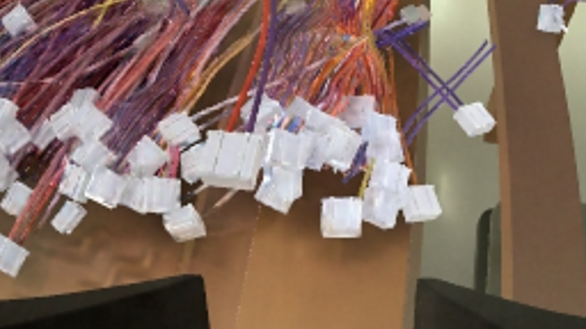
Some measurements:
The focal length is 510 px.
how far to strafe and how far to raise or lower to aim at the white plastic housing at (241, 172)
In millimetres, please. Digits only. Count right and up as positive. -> (-12, 19)
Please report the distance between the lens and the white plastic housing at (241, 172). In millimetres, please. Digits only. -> 83
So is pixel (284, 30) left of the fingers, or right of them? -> left
